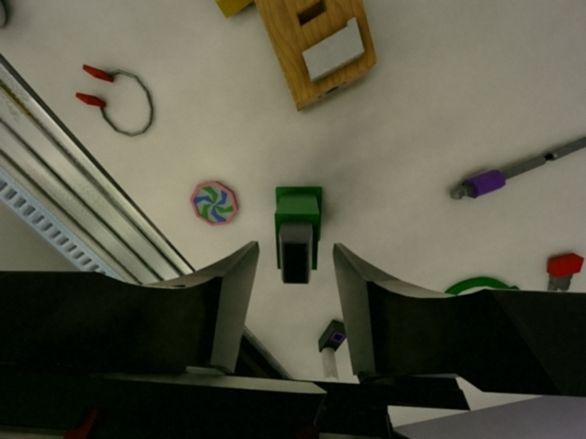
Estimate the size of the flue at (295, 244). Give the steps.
Physical size: about 4.3 cm
Edge pixels: (295, 220), (295, 284)
Size in pixels = 284 - 220 = 64 px
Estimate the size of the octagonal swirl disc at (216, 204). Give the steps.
Physical size: about 4.6 cm
Edge pixels: (194, 190), (234, 215)
Size in pixels = sqrt((234 - 194)^2 + (215 - 190)^2) = 47 px
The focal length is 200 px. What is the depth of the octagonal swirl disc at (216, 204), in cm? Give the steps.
Depth = focal length * physical size / size in pixels = 200 * 4.6 / 47 = 19.6 cm
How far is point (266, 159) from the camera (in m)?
0.19
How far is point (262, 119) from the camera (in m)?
0.17
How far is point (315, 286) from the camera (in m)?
0.24
